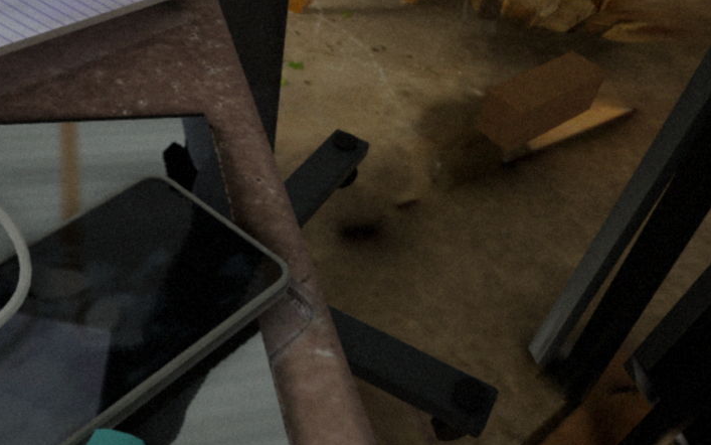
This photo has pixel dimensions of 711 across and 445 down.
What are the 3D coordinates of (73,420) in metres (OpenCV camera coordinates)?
(-0.085, 0.059, 0.199)

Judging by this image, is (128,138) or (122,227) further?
(128,138)

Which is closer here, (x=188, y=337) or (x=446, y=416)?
(x=188, y=337)

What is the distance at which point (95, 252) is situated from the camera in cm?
24.7

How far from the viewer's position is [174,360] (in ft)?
0.719

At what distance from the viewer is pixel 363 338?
1.160 metres

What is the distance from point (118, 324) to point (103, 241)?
0.131 ft

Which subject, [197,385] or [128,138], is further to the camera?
[128,138]

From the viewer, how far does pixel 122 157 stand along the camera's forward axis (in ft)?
0.987

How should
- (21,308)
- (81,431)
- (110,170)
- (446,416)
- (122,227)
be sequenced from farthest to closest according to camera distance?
1. (446,416)
2. (110,170)
3. (122,227)
4. (21,308)
5. (81,431)

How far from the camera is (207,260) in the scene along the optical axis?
25.4 centimetres

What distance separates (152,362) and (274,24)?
68.4 cm

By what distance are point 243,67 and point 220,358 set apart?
0.684 meters

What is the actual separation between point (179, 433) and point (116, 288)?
0.058 m

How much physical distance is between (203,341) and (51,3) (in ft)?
0.770

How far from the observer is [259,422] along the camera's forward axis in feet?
0.721

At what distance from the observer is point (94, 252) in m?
0.247

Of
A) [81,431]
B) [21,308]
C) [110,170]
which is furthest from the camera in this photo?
[110,170]

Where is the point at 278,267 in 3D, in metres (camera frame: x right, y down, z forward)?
(-0.030, 0.017, 0.257)

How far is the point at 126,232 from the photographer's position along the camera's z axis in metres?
0.257

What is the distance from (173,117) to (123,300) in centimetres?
12.2

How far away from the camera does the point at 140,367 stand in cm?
21.6

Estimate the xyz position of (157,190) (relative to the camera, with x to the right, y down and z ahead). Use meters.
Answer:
(-0.081, -0.013, 0.276)
